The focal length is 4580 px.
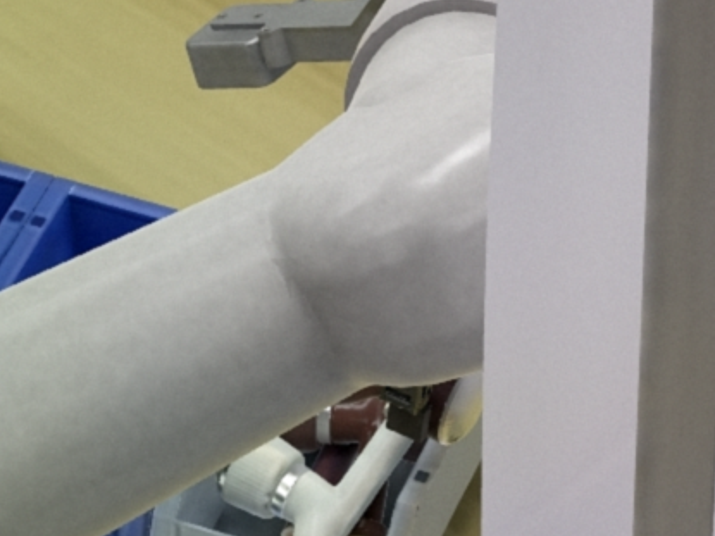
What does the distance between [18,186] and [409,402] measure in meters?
0.316

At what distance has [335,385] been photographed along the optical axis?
1.615m

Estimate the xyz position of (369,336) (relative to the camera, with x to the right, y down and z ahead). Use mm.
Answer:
(4, 24, 1582)

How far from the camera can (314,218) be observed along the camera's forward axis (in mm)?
1580

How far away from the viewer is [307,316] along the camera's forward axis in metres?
1.595

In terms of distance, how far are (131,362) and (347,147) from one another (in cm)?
10.6

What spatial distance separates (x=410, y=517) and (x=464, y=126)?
0.568 meters

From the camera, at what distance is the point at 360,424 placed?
2.199 metres

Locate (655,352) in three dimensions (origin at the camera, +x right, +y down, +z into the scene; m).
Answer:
(0.077, 0.022, 1.187)

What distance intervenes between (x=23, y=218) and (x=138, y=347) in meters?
0.657

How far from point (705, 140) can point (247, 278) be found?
486 mm

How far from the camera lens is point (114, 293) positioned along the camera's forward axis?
161.0cm

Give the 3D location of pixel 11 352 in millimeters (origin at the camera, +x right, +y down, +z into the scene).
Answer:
(-122, 30, 1611)

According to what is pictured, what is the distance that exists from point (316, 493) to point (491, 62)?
23.04 inches

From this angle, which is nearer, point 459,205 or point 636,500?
point 636,500

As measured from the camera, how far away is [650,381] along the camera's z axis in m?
1.196

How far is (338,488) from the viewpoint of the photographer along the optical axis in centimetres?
216.9

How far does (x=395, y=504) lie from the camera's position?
83.36 inches

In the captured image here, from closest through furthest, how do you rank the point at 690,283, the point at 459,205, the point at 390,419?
the point at 690,283 < the point at 459,205 < the point at 390,419

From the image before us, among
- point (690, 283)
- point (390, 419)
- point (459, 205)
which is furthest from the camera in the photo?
point (390, 419)

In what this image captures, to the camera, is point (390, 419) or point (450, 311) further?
point (390, 419)

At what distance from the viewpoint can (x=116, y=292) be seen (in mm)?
1610
